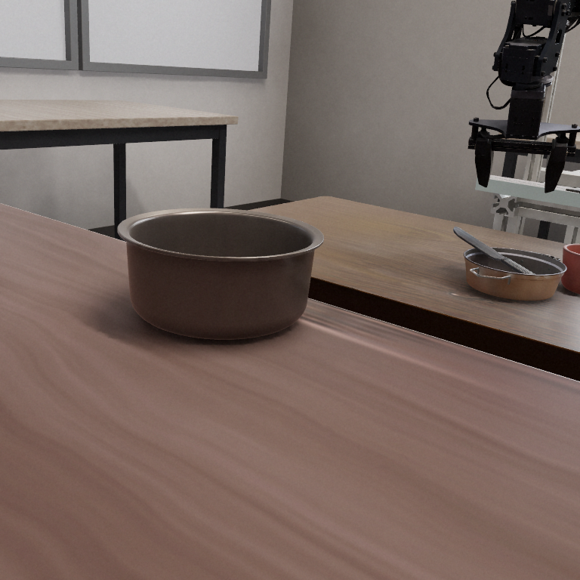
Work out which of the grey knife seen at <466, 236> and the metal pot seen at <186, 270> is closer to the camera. metal pot
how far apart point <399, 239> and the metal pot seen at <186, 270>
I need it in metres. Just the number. 0.532
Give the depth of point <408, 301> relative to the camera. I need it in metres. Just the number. 0.638
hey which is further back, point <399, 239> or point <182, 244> point <399, 239>
